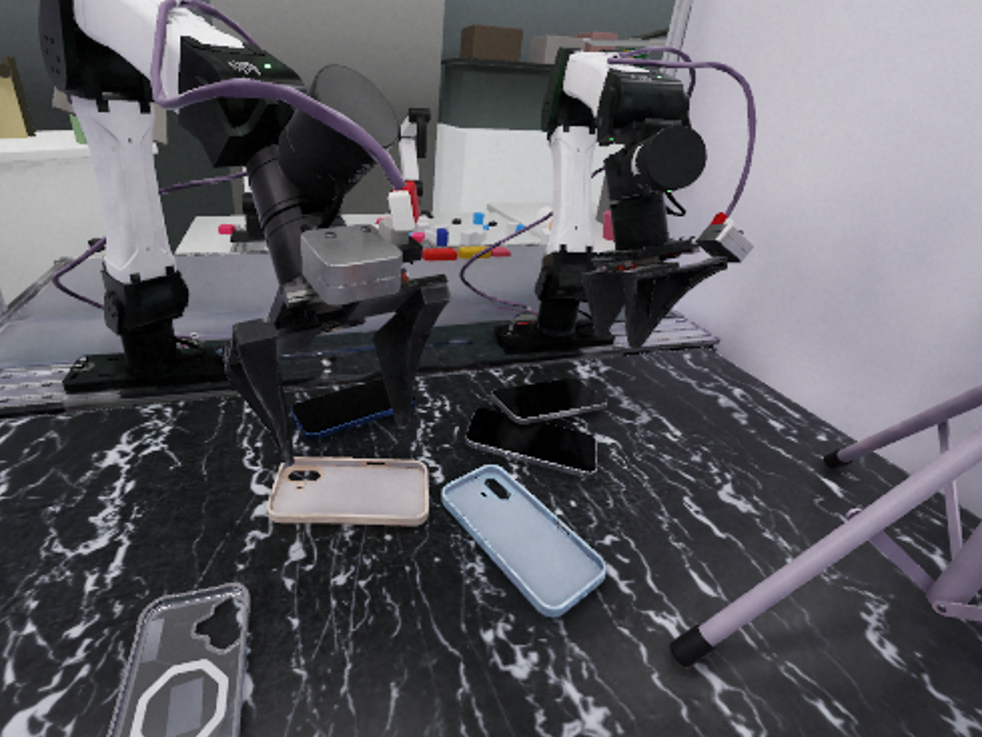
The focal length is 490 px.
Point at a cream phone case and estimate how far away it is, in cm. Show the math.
Location: (405, 491)
Endpoints: (273, 488), (428, 493)
Size in pixels = √((428 - 273)² + (493 - 488)²) = 155 px
Physical size ≈ 15.5 cm
Depth = focal length · physical size / size in pixels = 490 · 15.5 / 155 = 49.0 cm
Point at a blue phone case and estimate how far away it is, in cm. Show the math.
Location: (542, 569)
Endpoints: (461, 476), (583, 597)
Size in pixels = √((583 - 461)² + (597 - 476)²) = 172 px
Physical size ≈ 15.5 cm
Depth = focal length · physical size / size in pixels = 490 · 15.5 / 172 = 44.2 cm
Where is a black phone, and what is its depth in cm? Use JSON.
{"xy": [574, 395], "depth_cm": 64.4}
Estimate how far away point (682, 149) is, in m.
0.45
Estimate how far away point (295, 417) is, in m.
0.58
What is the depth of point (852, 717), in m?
0.33
